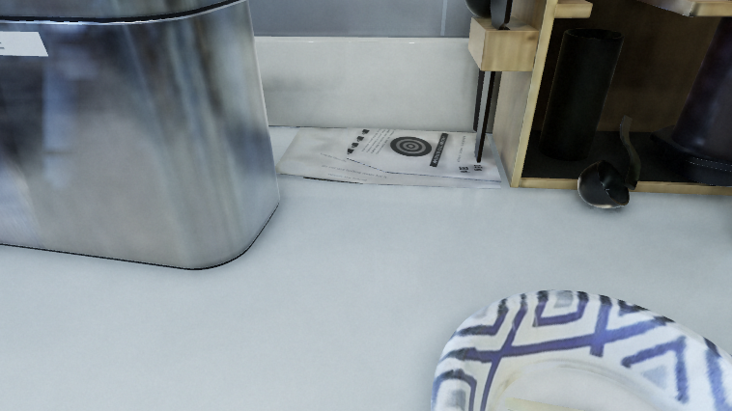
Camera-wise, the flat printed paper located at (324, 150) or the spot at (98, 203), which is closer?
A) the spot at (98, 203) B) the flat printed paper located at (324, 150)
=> A) the spot at (98, 203)
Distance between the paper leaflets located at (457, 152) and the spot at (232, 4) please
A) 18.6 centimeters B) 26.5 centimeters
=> B) 26.5 centimeters
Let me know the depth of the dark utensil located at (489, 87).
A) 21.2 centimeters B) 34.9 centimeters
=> B) 34.9 centimeters
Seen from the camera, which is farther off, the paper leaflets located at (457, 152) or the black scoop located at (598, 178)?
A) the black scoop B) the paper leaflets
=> B) the paper leaflets
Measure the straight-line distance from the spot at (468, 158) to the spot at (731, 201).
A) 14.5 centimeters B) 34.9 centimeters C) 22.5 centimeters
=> C) 22.5 centimeters
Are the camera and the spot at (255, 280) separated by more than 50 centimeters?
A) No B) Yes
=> A) No
